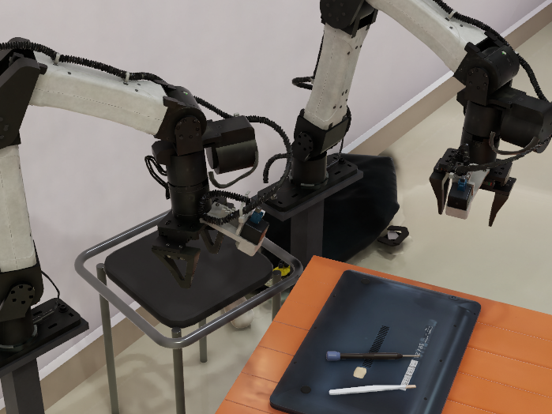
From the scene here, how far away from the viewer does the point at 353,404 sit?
53.51 inches

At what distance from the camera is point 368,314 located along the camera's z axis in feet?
4.963

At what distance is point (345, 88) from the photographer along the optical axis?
1.685 metres

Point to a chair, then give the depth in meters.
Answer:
(192,307), 1.668 meters

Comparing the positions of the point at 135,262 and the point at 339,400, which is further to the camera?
the point at 135,262

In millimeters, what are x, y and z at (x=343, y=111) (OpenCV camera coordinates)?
(115, -162, 1730)

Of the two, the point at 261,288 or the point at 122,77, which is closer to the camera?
the point at 122,77

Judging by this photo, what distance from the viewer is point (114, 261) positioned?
5.804 ft

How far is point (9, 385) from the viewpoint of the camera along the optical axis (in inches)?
58.87

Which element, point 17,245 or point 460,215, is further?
point 460,215

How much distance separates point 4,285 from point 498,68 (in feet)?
2.481

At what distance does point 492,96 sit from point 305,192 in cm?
43.0

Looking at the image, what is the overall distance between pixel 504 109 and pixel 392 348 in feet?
1.256

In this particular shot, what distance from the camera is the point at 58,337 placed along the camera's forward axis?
148.3 cm

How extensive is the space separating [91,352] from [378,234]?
0.751 m

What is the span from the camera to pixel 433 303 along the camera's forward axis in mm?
1536

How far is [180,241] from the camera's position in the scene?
1415mm

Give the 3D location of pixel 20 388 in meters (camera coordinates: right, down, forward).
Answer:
(-0.378, 0.268, 1.492)
